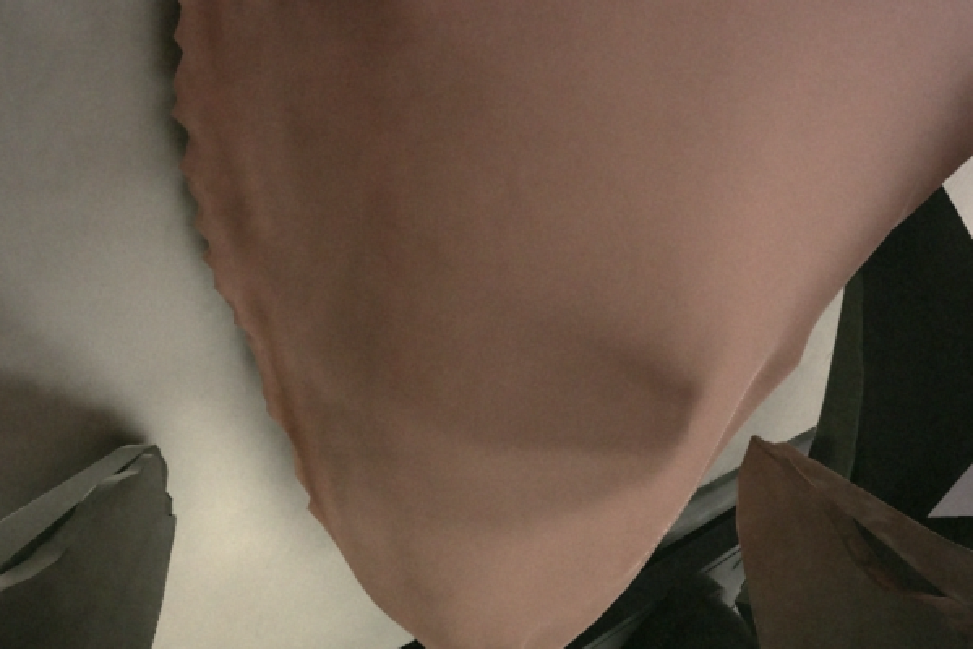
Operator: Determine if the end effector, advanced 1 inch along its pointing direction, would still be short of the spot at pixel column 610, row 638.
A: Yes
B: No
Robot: A
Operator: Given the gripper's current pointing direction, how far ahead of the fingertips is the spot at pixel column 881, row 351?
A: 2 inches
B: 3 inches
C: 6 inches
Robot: B
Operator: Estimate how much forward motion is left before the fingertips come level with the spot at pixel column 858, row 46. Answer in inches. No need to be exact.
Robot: 1 inch
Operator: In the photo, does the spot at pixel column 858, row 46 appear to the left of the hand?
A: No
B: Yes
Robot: A
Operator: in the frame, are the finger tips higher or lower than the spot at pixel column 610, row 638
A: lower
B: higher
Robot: B
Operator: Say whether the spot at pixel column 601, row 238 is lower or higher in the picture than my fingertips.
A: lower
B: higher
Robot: B
